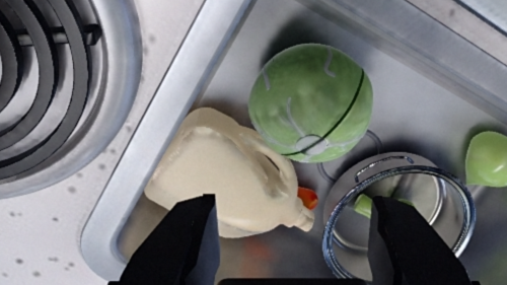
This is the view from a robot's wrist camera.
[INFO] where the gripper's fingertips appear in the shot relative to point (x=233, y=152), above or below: below
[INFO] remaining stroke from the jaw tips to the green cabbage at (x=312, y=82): 8.7 cm
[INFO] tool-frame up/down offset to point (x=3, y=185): down: 1.3 cm
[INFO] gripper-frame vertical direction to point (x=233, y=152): down
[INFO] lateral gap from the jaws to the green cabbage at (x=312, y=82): right: 0.9 cm
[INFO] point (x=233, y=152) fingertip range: 11.0 cm
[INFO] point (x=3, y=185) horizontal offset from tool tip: left: 12.0 cm
